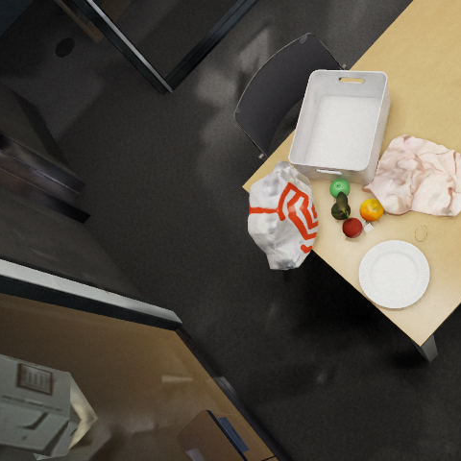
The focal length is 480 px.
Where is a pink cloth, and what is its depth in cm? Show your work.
Pixel: (422, 183)
Opposite edges: (411, 211), (447, 148)
Apparent span = sqrt((447 - 411)**2 + (211 - 148)**2) = 73 px
Physical span ~ 25.9 cm
Depth = focal length * physical span / apparent span = 480 * 25.9 / 73 = 170.3 cm
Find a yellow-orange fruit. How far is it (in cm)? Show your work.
Pixel: (370, 206)
Opposite edges: (366, 199), (376, 220)
Apparent span = sqrt((376 - 366)**2 + (220 - 199)**2) = 23 px
Physical span ~ 8.3 cm
Depth = focal length * physical span / apparent span = 480 * 8.3 / 23 = 173.2 cm
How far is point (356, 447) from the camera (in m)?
2.447
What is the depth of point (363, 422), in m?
2.473
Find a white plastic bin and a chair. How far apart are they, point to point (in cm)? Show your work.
White plastic bin: at (334, 120), depth ~ 190.5 cm
Chair: at (287, 84), depth ~ 198.1 cm
Offset in the image plane ~ 24.5 cm
Depth offset = 198.1 - 190.5 = 7.6 cm
Total distance = sqrt(offset in the image plane**2 + depth offset**2) = sqrt(24.5**2 + 7.6**2) = 25.7 cm
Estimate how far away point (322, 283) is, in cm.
276.4
